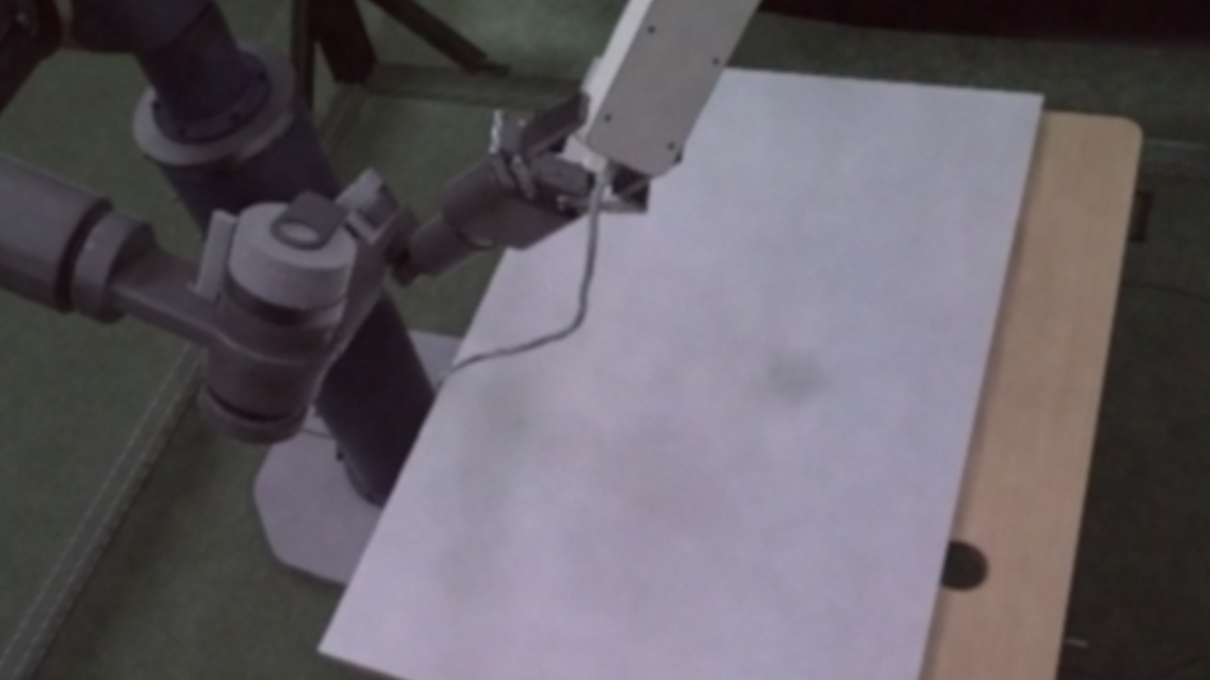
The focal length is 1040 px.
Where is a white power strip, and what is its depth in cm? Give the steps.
Pixel: (676, 60)
Edges: (623, 13), (726, 64)
Apparent span = sqrt((726 - 623)^2 + (64 - 13)^2) = 115 px
Actual span: about 7.4 cm
Distance = focal length * actual span / apparent span = 1040 * 7.4 / 115 = 66.9 cm
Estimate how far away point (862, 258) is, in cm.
104.7
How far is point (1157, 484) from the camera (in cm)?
149.9
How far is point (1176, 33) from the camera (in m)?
1.847
